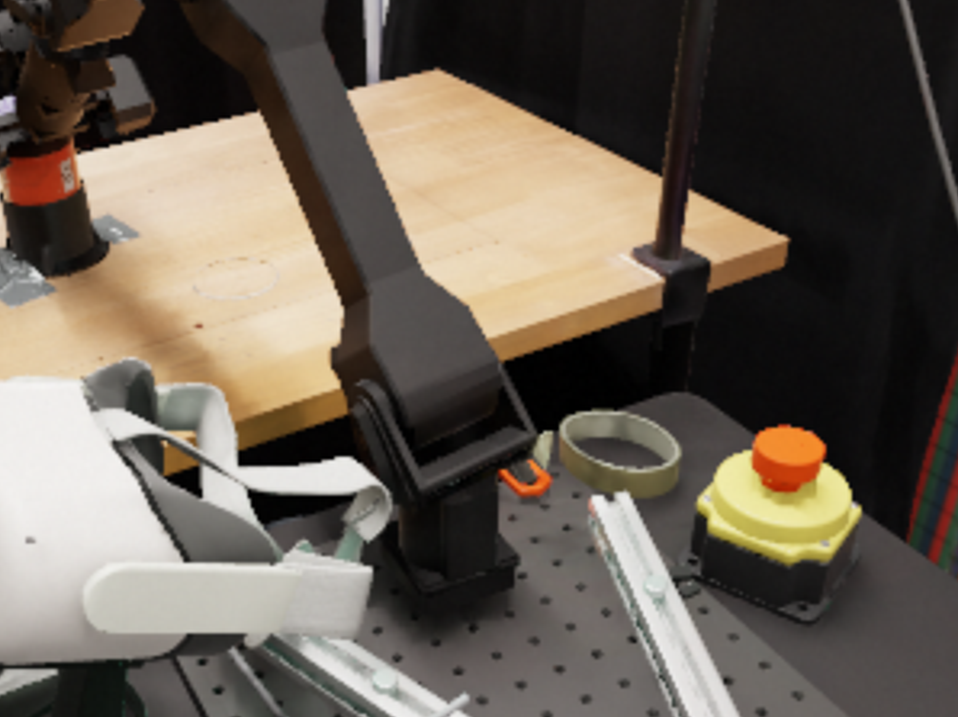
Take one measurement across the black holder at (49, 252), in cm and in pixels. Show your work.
Actual span ≈ 8.0 cm
Edge pixels: (7, 237), (92, 224)
Span in pixels = √((92 - 7)² + (237 - 224)²) = 86 px
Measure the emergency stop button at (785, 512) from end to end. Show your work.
Actual span ≈ 10.7 cm
Edge pixels: (748, 600), (818, 437)
Span in pixels = √((818 - 748)² + (600 - 437)²) = 177 px
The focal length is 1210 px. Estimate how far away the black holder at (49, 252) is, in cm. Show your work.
Depth = focal length · actual span / span in pixels = 1210 · 8.0 / 86 = 112.6 cm
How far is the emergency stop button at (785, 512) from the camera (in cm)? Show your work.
Depth = focal length · actual span / span in pixels = 1210 · 10.7 / 177 = 73.1 cm
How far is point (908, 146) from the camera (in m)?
1.145
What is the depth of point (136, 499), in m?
0.517
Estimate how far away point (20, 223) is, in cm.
111.0
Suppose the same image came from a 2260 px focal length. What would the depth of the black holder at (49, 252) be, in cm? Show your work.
Depth = focal length · actual span / span in pixels = 2260 · 8.0 / 86 = 210.2 cm
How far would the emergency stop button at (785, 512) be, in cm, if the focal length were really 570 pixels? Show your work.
Depth = focal length · actual span / span in pixels = 570 · 10.7 / 177 = 34.5 cm
